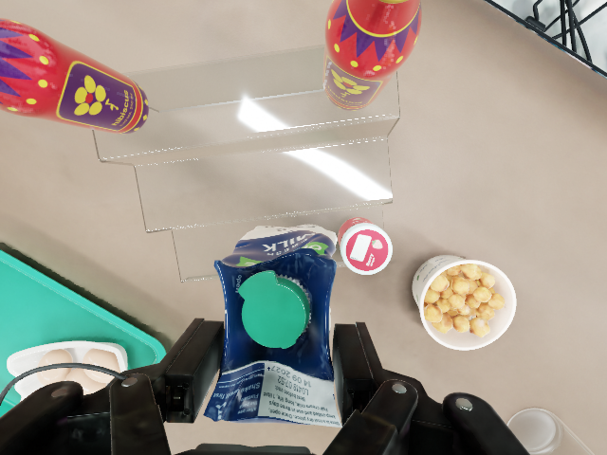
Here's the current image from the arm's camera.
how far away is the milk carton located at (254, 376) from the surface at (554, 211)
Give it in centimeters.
Around 47.7 cm.

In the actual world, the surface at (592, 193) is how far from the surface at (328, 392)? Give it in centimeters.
Around 49.6 cm.

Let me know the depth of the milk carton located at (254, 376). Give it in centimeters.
Around 15.5 cm.

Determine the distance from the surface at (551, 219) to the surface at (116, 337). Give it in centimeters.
Around 65.2 cm.

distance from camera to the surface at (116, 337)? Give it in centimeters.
Around 49.9 cm.

